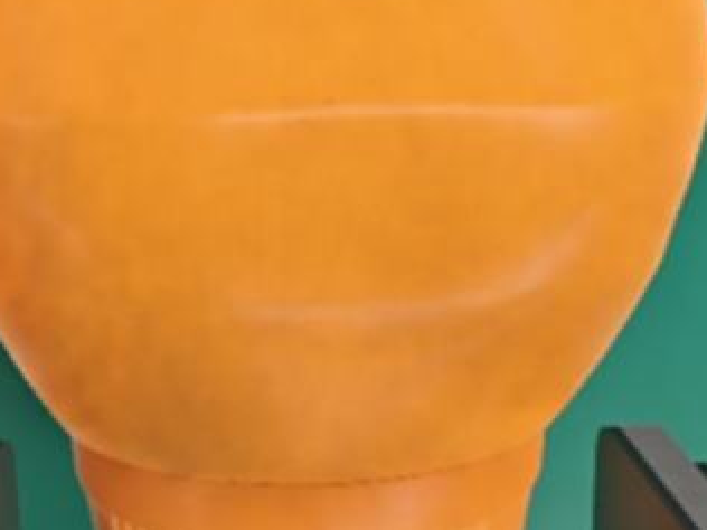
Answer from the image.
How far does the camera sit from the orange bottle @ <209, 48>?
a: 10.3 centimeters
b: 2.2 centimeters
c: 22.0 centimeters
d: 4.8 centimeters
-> a
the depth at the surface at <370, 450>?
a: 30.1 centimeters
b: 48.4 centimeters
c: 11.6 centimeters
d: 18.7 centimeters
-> c
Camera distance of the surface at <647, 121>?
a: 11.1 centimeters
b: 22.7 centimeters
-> a
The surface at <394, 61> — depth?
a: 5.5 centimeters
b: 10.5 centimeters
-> b
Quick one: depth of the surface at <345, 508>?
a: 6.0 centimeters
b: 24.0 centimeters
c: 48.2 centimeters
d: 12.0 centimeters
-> d
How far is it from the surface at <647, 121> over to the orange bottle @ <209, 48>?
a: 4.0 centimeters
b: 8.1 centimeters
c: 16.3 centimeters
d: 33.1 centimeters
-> a
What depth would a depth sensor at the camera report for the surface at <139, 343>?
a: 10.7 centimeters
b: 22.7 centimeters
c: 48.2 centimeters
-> a
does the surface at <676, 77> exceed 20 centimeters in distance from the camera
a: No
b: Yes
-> a
